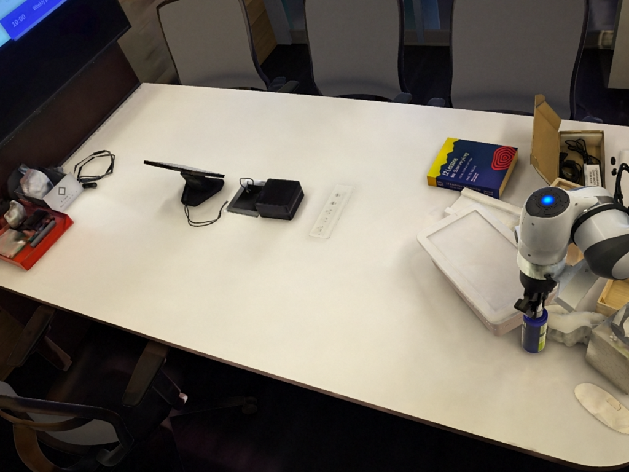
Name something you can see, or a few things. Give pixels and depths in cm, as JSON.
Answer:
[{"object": "white box", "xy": [73, 188], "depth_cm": 214.4}, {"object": "chair", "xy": [125, 369], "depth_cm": 189.1}, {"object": "cardboard box", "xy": [544, 163], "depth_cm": 154.1}, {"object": "black touch screen", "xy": [198, 190], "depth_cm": 197.8}]

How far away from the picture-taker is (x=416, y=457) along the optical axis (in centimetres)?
192.2

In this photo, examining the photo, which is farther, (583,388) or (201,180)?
(201,180)

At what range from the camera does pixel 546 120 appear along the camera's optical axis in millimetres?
1651

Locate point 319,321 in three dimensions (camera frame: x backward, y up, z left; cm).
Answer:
(-149.3, -23.6, -1.4)

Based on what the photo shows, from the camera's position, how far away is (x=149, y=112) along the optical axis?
2.46m

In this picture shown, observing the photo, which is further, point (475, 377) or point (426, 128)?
point (426, 128)

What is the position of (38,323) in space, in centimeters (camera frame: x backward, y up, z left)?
(-183.6, -29.7, 93.6)

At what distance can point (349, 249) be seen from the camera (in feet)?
5.36

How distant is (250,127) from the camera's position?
2186 mm

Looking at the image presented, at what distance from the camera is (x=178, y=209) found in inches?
77.18

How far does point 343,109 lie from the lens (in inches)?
83.03

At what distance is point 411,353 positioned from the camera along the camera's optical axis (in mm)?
1363

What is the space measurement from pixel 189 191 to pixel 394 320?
94.7 cm

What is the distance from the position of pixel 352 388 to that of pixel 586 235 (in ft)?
2.20

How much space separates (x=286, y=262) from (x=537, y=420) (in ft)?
2.67

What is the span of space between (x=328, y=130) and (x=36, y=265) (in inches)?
46.19
